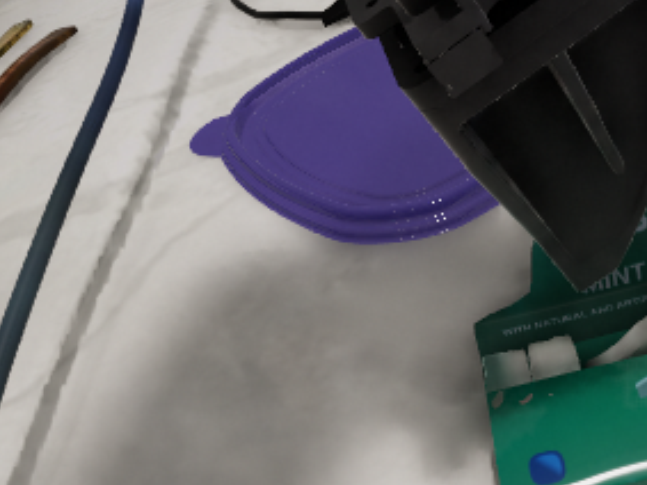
1. Estimate the camera's range to the black power cord at <339, 10>.
[A] 0.115 m
[B] 0.221 m
[C] 0.423 m
[C]
2. Estimate the camera's range to point <590, 447>.
[A] 0.091 m
[B] 0.026 m
[C] 0.048 m
[D] 0.169 m
[D]
3. Estimate the camera's range to point <104, 200>.
[A] 0.351 m
[B] 0.183 m
[C] 0.673 m
[A]
